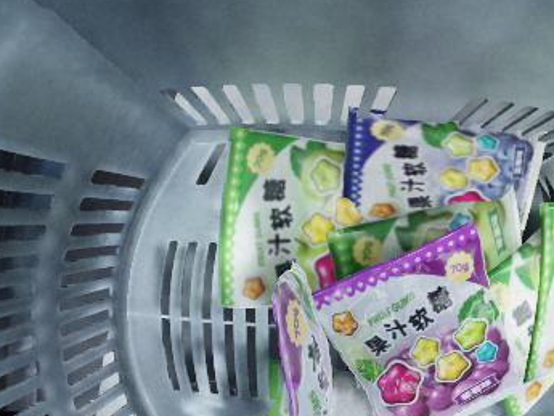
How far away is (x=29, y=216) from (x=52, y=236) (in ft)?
0.077

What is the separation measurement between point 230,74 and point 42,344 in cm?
17.2

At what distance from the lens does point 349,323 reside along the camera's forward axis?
0.667 feet

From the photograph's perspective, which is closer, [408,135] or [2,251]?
[2,251]

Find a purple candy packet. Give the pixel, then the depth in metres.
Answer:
(429, 312), 0.193 metres

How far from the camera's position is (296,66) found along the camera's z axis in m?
0.156

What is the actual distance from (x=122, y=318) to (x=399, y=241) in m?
0.197

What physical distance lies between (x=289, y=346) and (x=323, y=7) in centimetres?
11.5

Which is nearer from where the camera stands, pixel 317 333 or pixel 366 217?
pixel 317 333

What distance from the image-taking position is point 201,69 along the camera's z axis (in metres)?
0.159

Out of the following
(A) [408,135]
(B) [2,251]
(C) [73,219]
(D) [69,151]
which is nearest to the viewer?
(B) [2,251]

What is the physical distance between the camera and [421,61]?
14.1 cm

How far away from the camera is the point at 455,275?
189 millimetres

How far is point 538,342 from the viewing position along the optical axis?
0.195m

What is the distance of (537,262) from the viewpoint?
0.201 m

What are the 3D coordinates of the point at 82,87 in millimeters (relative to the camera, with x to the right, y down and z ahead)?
(-86, -55, 148)

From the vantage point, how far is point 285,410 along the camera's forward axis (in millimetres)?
237

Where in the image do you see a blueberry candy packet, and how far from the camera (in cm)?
[419, 153], 21.1 cm

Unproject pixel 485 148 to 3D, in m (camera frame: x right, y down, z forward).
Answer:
(0.128, -0.038, 0.207)
